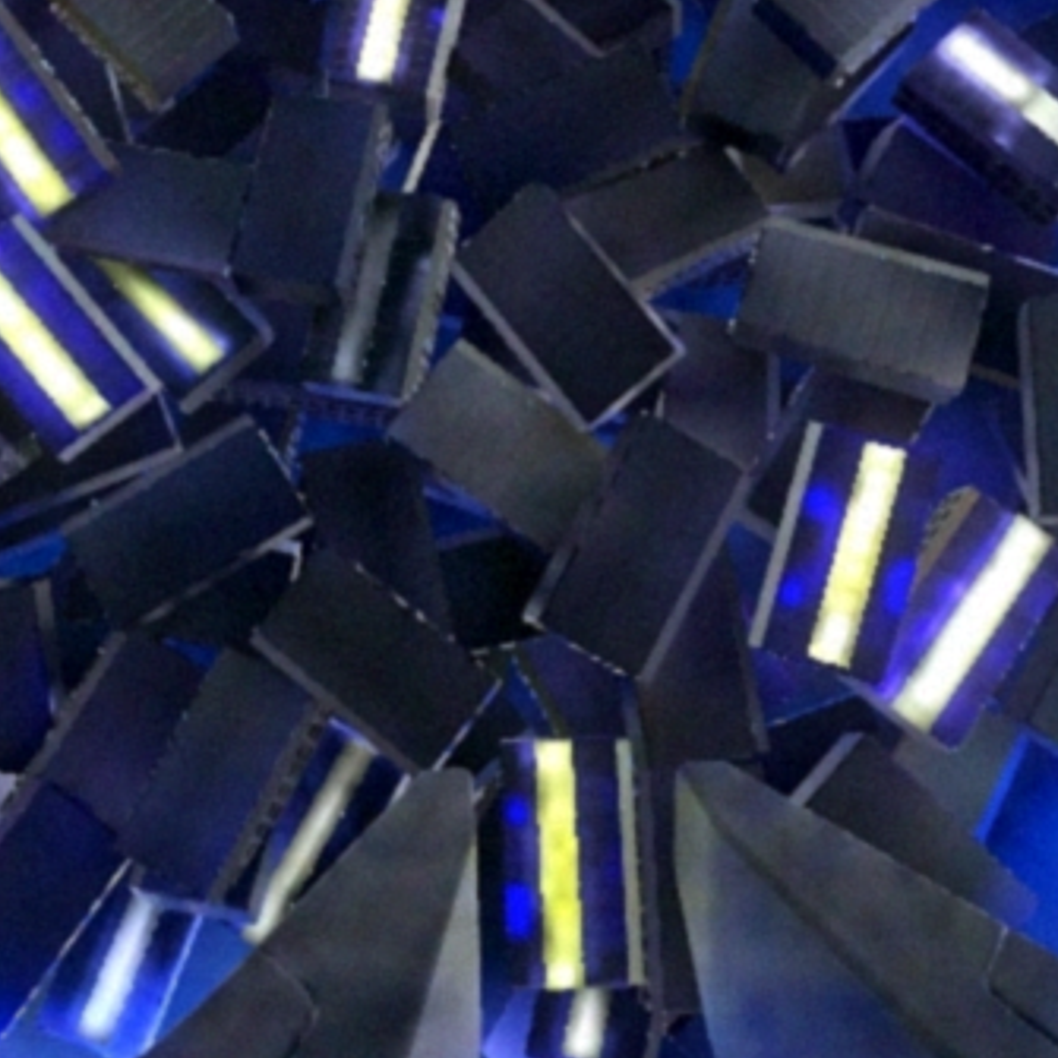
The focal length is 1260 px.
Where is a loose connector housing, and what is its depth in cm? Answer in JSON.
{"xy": [547, 860], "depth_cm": 11.4}
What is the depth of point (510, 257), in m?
0.121
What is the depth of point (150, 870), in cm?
11.7
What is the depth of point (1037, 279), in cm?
12.4
